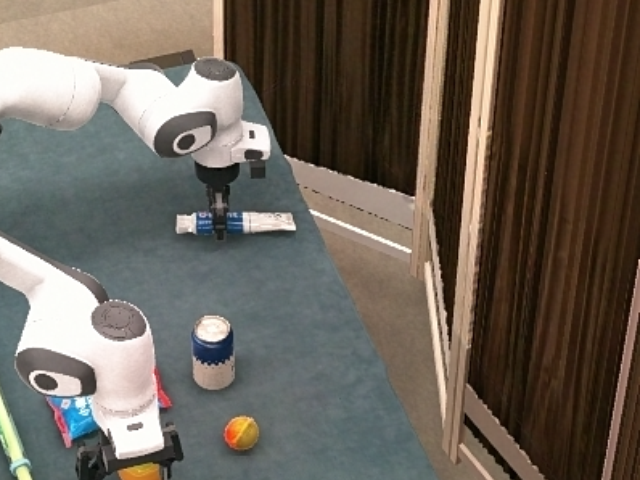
**Question:** open gripper how much for the fruit?
(1) 0.23 meters (2) 0.11 meters (3) 0.05 meters
**Answer:** (3)

**Question:** Can you tell how far the fruit is from the camera?
(1) 1.44 meters (2) 3.10 meters
**Answer:** (2)

